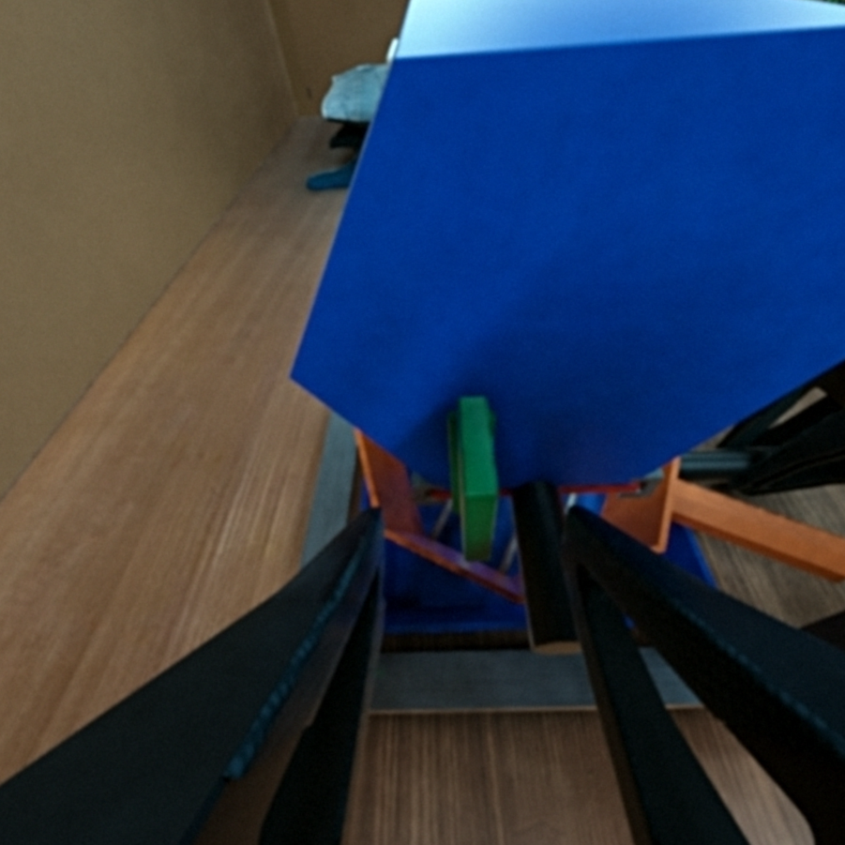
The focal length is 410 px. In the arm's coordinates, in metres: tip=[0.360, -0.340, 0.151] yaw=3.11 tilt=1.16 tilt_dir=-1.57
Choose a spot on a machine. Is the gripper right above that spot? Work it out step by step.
Machine: pixel (702, 271)
Spot straight below the gripper: (470, 629)
Offset right in the picture ≈ 0.043 m
Offset up in the picture ≈ 0.031 m
Picture right, in the arm's axes = (cos(yaw), sin(yaw)) = (cos(3.11), sin(3.11)) = (-1.000, 0.032)
Picture up, in the arm's axes = (-sin(yaw), cos(yaw)) = (-0.032, -1.000)
Move = offset right × picture right + offset up × picture up = 0.043 × (-1.000, 0.032) + 0.031 × (-0.032, -1.000) = (-0.044, -0.030) m
New position = tip + move = (0.360, -0.340) + (-0.044, -0.030) = (0.316, -0.370) m
Length of the move = √((-0.044)² + (-0.030)²) = 0.053 m
Lined up (within 0.02 m)? 0.053 ≥ 0.02, so no
